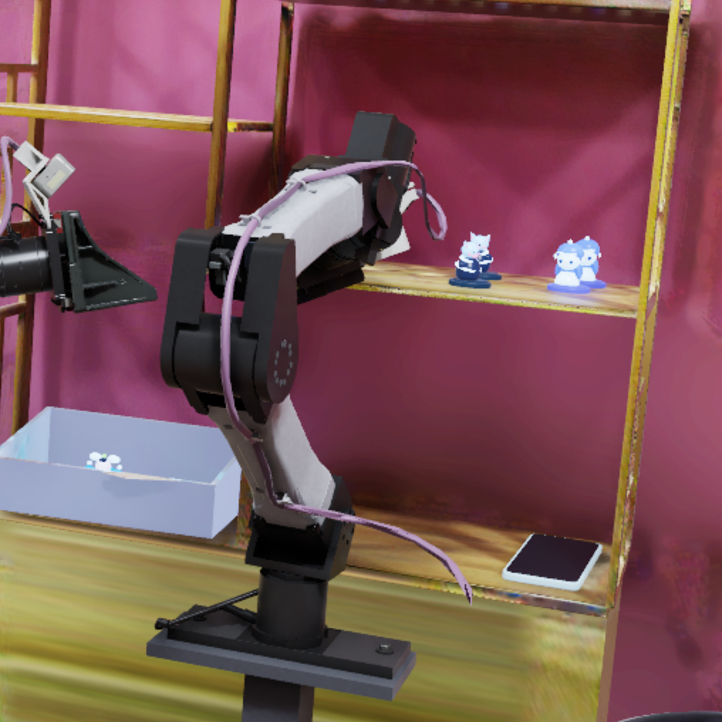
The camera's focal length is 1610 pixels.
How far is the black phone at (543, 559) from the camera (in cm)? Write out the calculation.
True size ≈ 8.4 cm
Edge pixels: (514, 555), (592, 568)
Apparent size = sqrt((592 - 514)^2 + (568 - 555)^2) = 79 px
Depth = focal length * true size / apparent size = 1610 * 8.4 / 79 = 171.2 cm
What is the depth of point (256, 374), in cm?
121.2
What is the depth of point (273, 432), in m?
1.29
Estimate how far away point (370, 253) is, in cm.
145.8
